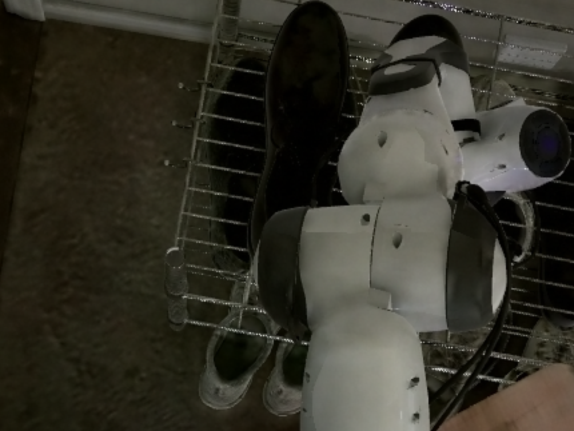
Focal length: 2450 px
The distance from the camera to point [79, 226] comes out to 11.3 feet.
Of the two, point [393, 47] and point [130, 82], the farther is point [130, 82].
The distance from the camera to point [218, 123] comes out to 10.7 feet.
